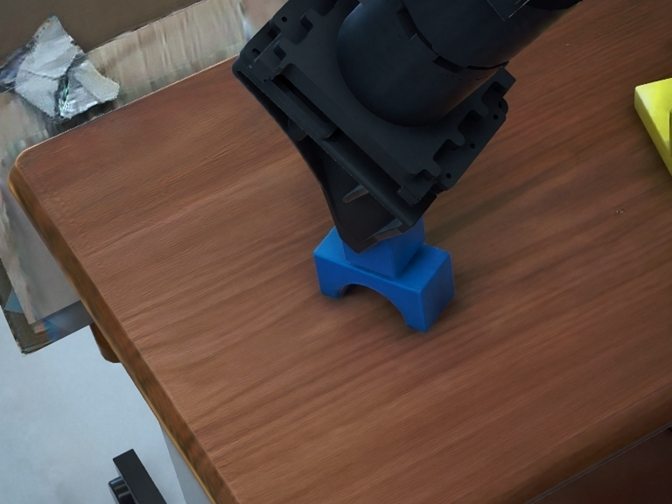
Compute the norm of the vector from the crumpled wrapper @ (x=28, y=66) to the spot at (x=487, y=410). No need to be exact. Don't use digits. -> thirty-four centimetres
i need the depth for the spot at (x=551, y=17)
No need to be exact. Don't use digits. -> fifty-nine centimetres
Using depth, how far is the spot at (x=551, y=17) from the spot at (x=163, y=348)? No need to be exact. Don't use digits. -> twenty-nine centimetres
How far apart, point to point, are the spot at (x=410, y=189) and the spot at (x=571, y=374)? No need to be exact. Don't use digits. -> fourteen centimetres
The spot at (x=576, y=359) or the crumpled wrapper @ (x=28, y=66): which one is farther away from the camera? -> the crumpled wrapper @ (x=28, y=66)
